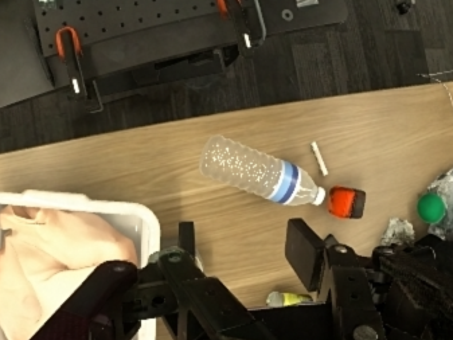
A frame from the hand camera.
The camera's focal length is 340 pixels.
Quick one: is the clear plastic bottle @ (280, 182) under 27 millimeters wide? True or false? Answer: False.
